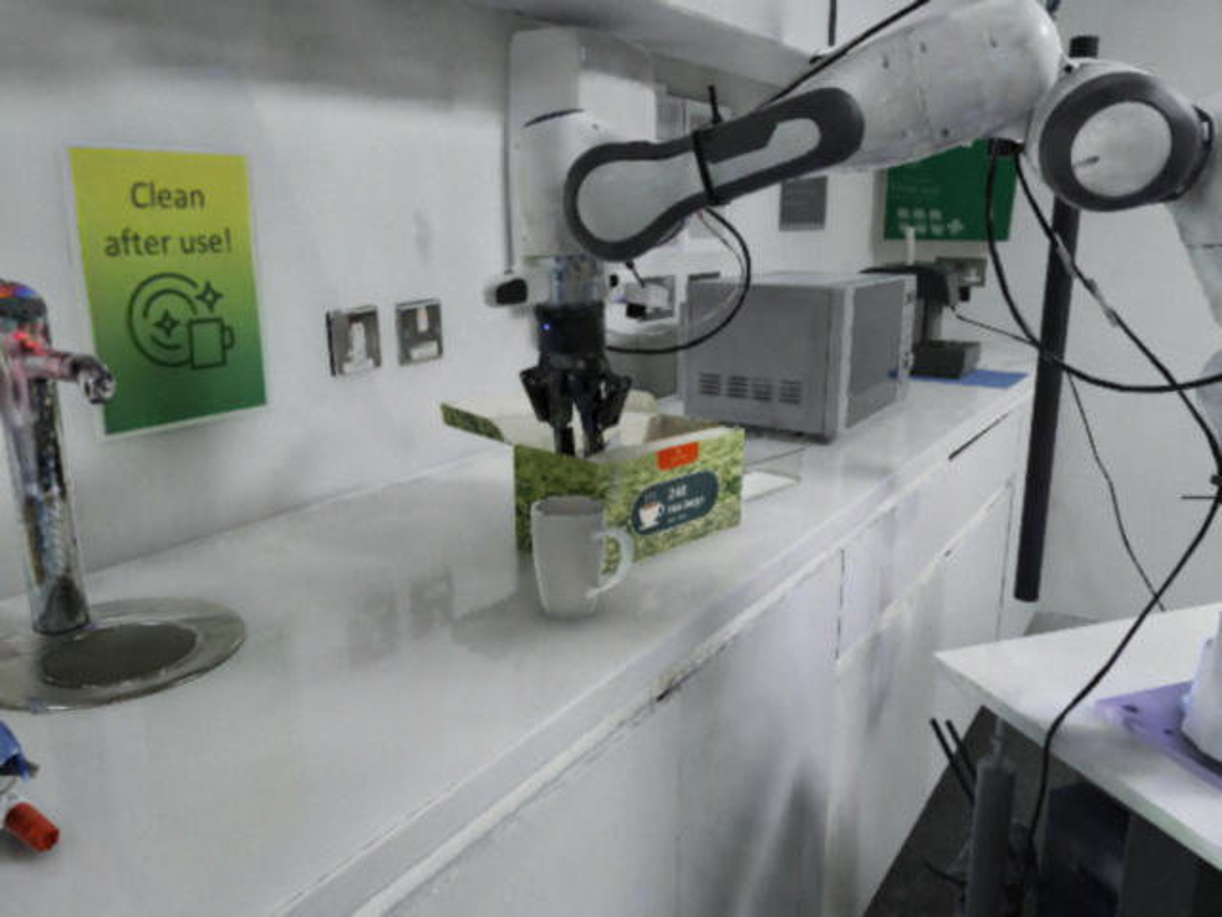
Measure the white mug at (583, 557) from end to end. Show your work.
True size ≈ 11.1 cm
Opposite edges: (579, 497), (587, 612)
Apparent size = √((587 − 579)² + (612 − 497)²) = 115 px
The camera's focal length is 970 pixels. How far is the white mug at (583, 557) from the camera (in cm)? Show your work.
Depth = focal length × true size ÷ apparent size = 970 × 11.1 ÷ 115 = 93.6 cm
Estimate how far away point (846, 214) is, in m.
2.748
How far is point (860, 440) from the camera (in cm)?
163.8
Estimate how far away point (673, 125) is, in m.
1.883
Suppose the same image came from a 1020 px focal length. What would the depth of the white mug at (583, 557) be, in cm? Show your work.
Depth = focal length × true size ÷ apparent size = 1020 × 11.1 ÷ 115 = 98.5 cm
